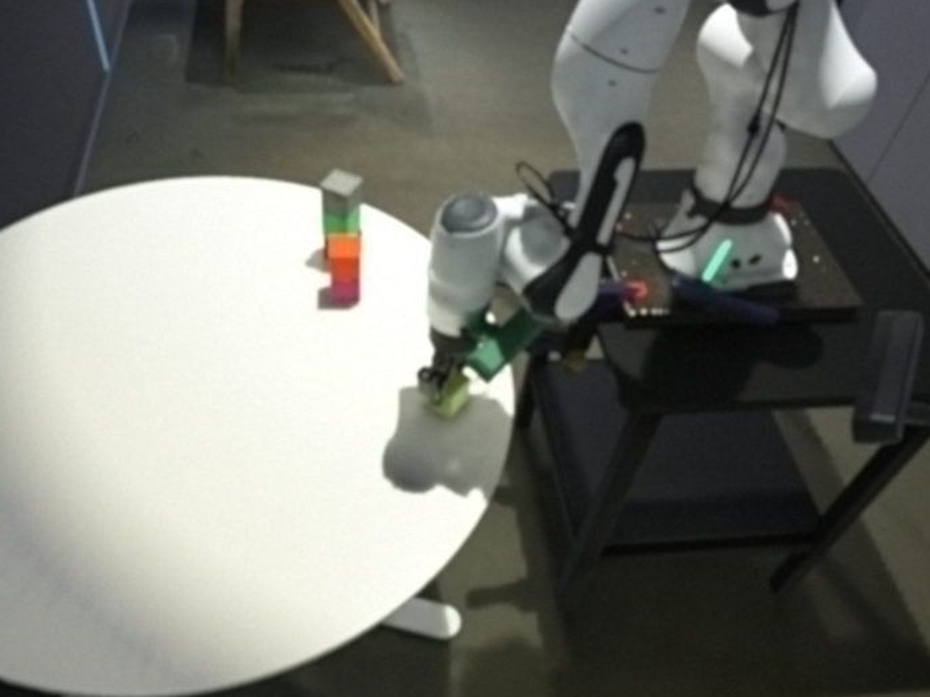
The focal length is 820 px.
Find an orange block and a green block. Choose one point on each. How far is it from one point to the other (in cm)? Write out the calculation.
Orange block: pixel (349, 261), depth ≈ 131.1 cm
Green block: pixel (355, 219), depth ≈ 139.2 cm
Difference across the image ≈ 8.3 cm
Depth difference = 139.2 - 131.1 = 8.1 cm
Total distance = sqrt(difference across the image^2 + depth difference^2) = sqrt(8.3^2 + 8.1^2) = 11.6 cm
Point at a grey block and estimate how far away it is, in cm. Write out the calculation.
Pixel: (347, 190)
Edge pixels: (333, 214), (348, 173)
Apparent size = sqrt((348 - 333)^2 + (214 - 173)^2) = 44 px
Actual size ≈ 7.2 cm
Distance from the camera = focal length * actual size / apparent size = 820 * 7.2 / 44 = 134.2 cm
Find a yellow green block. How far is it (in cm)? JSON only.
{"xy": [462, 389], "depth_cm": 121.5}
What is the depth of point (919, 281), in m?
1.439
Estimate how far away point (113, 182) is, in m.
2.705
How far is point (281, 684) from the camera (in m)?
1.672
